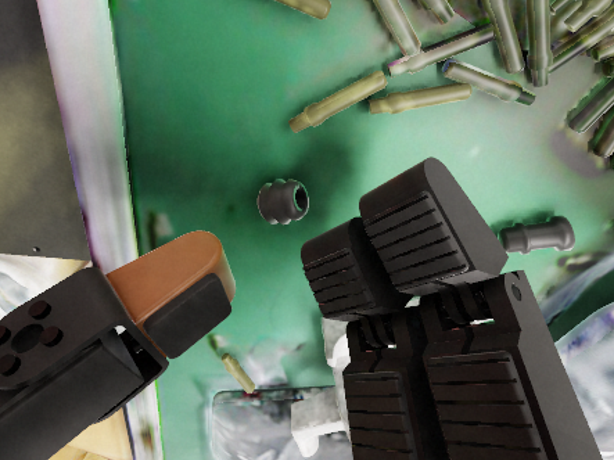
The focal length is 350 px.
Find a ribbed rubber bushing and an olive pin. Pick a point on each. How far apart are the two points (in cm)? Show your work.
Ribbed rubber bushing: pixel (288, 207), depth ≈ 11.7 cm
Olive pin: pixel (413, 101), depth ≈ 11.0 cm
Offset in the image plane ≈ 5.1 cm
Depth offset = 11.7 - 11.0 = 0.7 cm
Distance = sqrt(offset in the image plane^2 + depth offset^2) = sqrt(5.1^2 + 0.7^2) = 5.1 cm
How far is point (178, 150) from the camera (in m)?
0.121
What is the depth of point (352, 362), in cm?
11.1
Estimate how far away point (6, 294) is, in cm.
67.4
